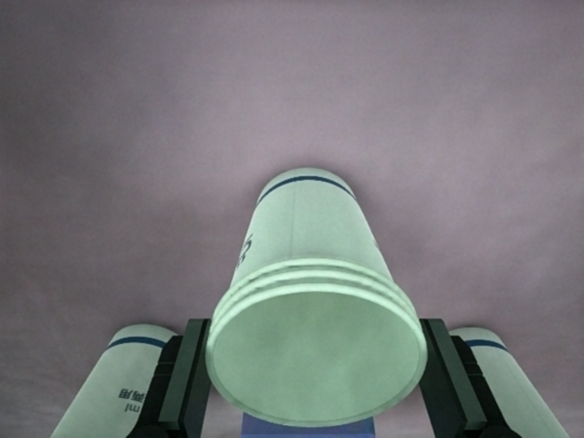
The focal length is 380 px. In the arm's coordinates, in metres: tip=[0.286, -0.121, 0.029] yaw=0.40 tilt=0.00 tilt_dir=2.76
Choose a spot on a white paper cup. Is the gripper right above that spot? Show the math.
White paper cup: at (280, 337)
Spot straight below the gripper: (308, 229)
Gap right in the image ≈ -0.013 m
Gap up in the image ≈ -0.028 m
Image right, in the arm's axes = (cos(yaw), sin(yaw)) = (cos(0.40), sin(0.40)) = (0.921, 0.389)
Image up, in the arm's axes = (-sin(yaw), cos(yaw)) = (-0.389, 0.921)
Move = gap right × image right + gap up × image up = -0.013 × (0.921, 0.389) + (-0.028) × (-0.389, 0.921) = (-0.001, -0.031) m
New position = tip + move = (0.286, -0.121) + (-0.001, -0.031) = (0.285, -0.152) m
Distance to move = √((-0.001)² + (-0.031)²) = 0.031 m
Lined up (within 0.02 m)? 0.031 ≥ 0.02, so no
